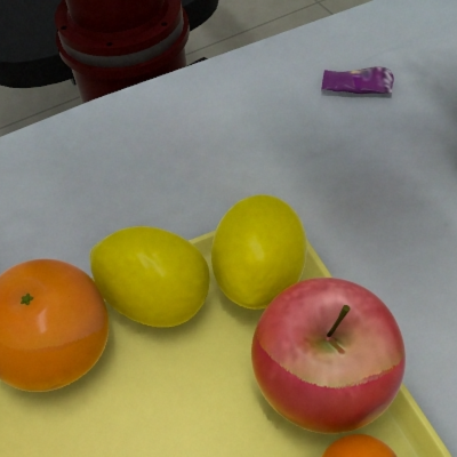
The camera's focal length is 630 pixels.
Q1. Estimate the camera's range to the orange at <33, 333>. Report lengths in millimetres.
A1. Roughly 338 mm

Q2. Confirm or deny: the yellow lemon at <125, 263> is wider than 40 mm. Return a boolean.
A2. True

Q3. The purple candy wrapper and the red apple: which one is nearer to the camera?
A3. The red apple

